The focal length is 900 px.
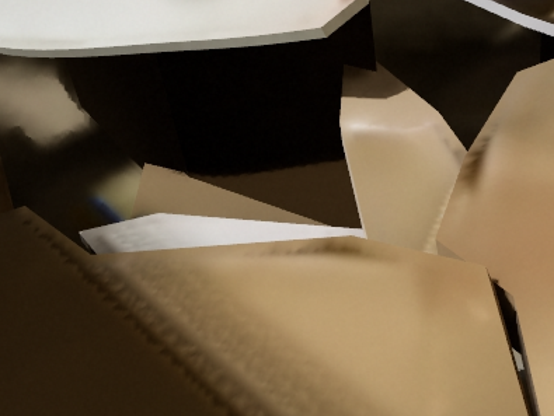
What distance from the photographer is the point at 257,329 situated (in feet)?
0.476

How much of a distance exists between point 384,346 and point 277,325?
20 mm

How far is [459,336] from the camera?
128 millimetres

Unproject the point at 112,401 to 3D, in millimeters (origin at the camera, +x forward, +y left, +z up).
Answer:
(148, 27, -32)

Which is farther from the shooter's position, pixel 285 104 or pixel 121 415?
pixel 285 104

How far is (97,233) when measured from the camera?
19.9cm

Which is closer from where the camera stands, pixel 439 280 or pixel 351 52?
pixel 439 280

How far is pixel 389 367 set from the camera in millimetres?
129

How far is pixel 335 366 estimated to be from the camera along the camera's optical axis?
134mm

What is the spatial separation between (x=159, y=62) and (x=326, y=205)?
0.221ft

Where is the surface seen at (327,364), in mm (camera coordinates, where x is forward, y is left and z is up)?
(134, -8, -24)

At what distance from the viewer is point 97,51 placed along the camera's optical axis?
0.763 feet

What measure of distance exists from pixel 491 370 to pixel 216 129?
6.68 inches

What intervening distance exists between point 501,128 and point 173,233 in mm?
73

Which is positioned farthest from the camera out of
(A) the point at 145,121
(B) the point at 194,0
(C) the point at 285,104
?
(A) the point at 145,121

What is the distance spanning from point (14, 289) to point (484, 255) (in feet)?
0.306

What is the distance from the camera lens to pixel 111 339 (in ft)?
0.519

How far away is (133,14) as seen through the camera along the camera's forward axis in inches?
9.18

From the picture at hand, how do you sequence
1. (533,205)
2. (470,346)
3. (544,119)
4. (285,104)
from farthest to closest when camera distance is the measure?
(285,104) → (544,119) → (533,205) → (470,346)

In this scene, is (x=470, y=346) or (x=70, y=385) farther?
(x=70, y=385)

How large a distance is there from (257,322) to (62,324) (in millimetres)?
42

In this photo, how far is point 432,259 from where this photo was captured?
0.139 meters

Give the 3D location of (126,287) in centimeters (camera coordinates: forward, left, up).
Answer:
(16.5, 2.8, -1.5)
